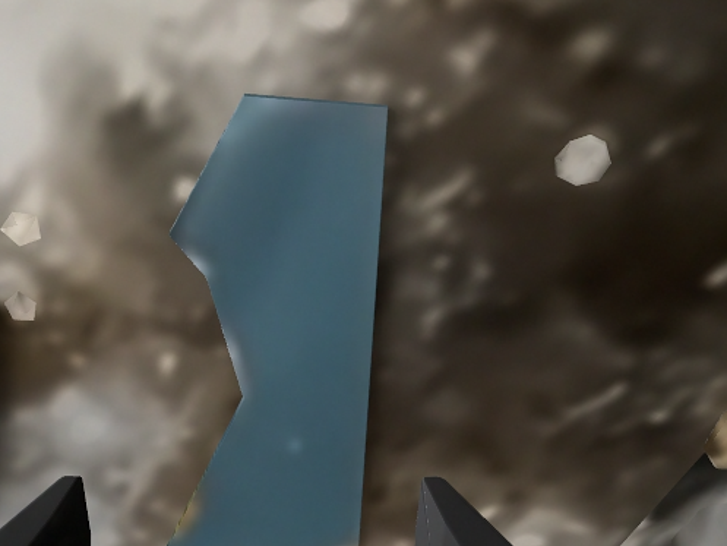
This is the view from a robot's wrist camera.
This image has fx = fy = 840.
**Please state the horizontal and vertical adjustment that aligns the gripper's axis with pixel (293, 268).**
0.7 centimetres right, then 1.4 centimetres up

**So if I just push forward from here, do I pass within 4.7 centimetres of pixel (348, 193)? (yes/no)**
yes

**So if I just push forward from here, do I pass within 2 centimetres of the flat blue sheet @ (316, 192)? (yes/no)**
no

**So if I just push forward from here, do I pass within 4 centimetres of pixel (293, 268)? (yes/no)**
yes

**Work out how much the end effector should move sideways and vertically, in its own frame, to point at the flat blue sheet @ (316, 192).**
1.1 centimetres right, then 3.0 centimetres up

